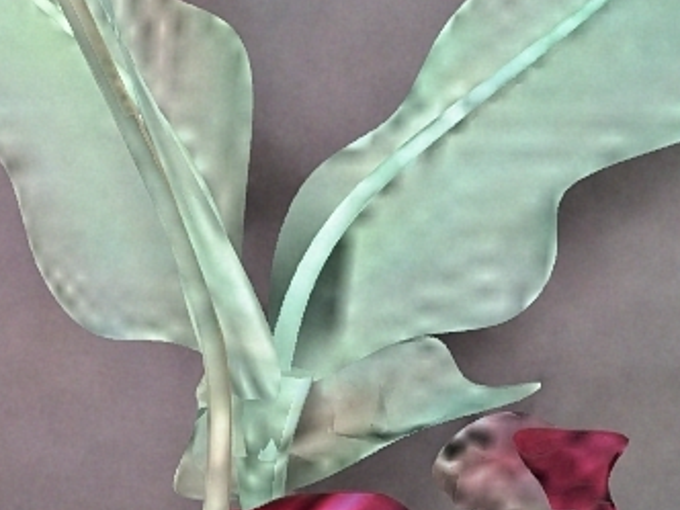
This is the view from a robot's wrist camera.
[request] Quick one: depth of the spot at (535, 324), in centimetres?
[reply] 13 centimetres
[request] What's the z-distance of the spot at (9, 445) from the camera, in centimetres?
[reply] 13 centimetres
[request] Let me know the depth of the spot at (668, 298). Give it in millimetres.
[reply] 134 millimetres
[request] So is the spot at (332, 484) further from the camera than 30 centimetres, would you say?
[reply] No
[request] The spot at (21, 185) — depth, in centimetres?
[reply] 9 centimetres
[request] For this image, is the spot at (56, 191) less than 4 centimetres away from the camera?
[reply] No
